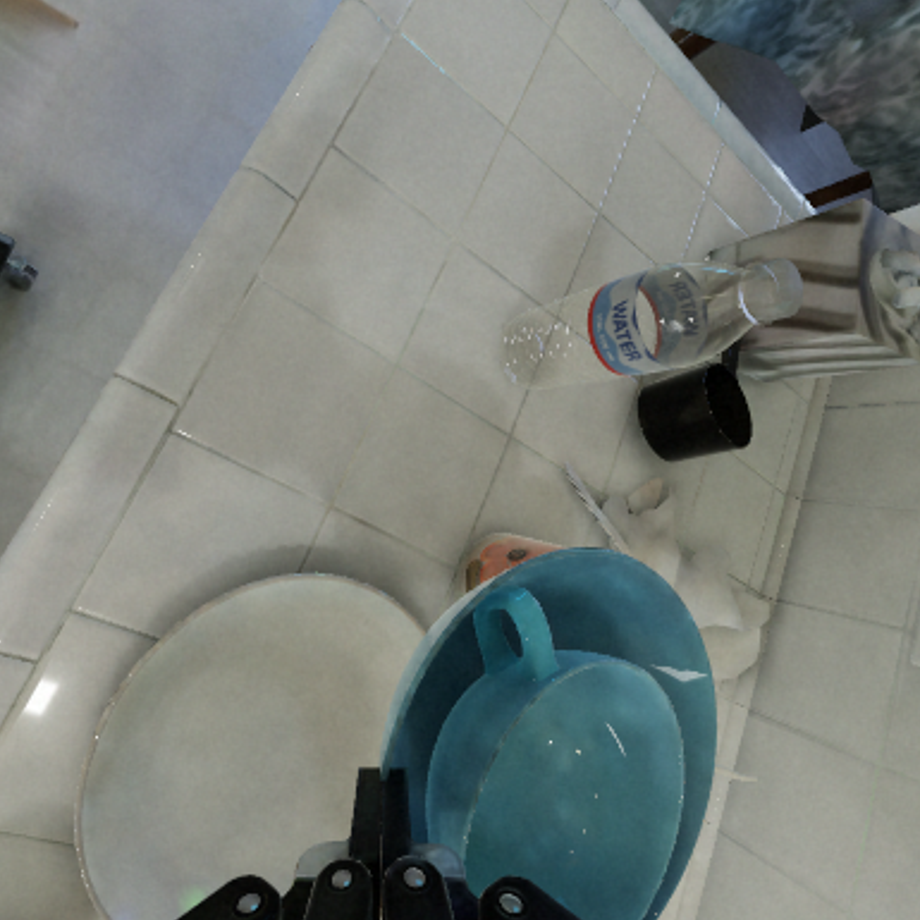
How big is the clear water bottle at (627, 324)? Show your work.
Physical span ≈ 17.0 cm
Endpoints: (499, 351), (747, 299)
Apparent span = √((747 − 499)² + (351 − 299)²) = 253 px
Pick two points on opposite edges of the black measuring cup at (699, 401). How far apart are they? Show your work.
Physical span ≈ 9.3 cm
Endpoints: (638, 414), (743, 393)
Apparent span = √((743 − 638)² + (414 − 393)²) = 107 px
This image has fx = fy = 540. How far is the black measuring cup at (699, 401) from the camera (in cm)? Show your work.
Distance = focal length × physical span / apparent span = 540 × 9.3 / 107 = 46.9 cm
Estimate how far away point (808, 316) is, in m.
0.446
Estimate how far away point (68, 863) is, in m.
0.292
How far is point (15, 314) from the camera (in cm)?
105.6
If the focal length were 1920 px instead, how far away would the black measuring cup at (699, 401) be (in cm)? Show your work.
Distance = focal length × physical span / apparent span = 1920 × 9.3 / 107 = 166.9 cm
